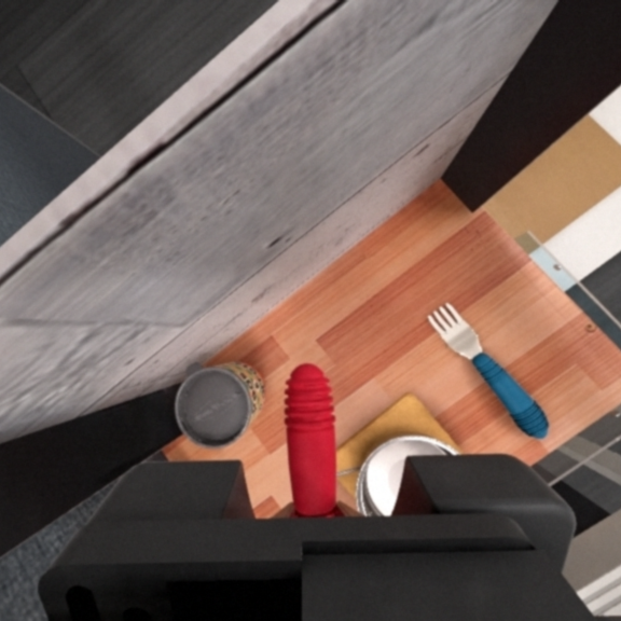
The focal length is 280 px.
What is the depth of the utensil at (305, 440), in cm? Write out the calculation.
Real span ≈ 2.2 cm
Endpoints: (287, 440), (335, 440)
Span in the image = 335 - 287 = 48 px
Depth = focal length * real span / span in the image = 280 * 2.2 / 48 = 12.8 cm
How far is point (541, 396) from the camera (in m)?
0.259
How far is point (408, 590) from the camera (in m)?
0.030
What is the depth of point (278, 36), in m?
0.062
